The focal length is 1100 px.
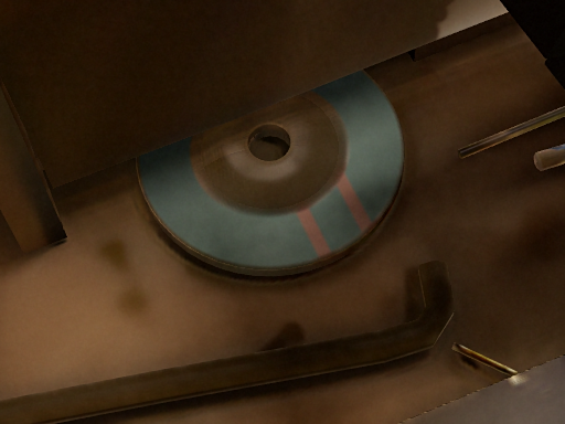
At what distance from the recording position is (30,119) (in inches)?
14.21

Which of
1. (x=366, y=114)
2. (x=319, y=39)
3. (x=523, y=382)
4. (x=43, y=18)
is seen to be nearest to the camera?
(x=43, y=18)

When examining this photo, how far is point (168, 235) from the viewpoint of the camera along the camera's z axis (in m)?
0.399

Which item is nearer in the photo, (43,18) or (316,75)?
(43,18)

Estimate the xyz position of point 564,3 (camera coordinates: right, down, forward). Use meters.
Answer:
(0.059, -0.044, 0.232)

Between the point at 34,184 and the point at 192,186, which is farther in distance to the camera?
the point at 192,186

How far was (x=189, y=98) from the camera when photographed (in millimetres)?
387

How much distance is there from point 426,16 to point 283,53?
5.8 centimetres

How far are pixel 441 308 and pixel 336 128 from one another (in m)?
0.083

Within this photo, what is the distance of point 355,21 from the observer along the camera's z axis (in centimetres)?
39.0

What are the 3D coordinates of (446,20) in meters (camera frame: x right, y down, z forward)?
(0.061, -0.072, 0.414)

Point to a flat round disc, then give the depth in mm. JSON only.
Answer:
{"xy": [329, 142], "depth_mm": 408}

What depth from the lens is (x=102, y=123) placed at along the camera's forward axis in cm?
37.9

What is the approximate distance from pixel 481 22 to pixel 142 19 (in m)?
0.149

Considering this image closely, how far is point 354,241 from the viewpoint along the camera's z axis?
390mm

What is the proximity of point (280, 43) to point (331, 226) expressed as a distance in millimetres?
67

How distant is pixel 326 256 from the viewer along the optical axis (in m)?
0.388

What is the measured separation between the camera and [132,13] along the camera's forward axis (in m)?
0.337

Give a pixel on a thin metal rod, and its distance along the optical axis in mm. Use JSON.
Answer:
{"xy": [554, 158], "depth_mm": 402}

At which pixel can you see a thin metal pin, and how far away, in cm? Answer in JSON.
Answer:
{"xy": [488, 361], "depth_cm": 36.9}
